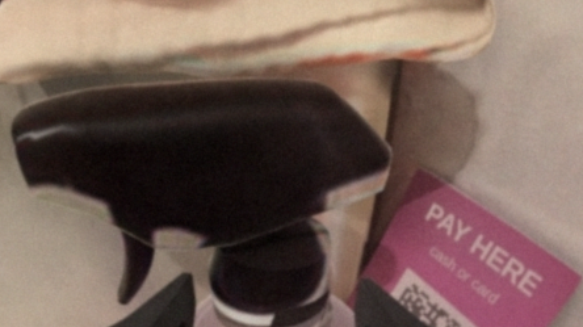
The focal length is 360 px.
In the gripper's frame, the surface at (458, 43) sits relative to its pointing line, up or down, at 7.2 cm up.
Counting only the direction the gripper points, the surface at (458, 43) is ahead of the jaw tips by 1.8 cm.
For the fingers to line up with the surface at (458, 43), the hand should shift 5.3 cm to the right.
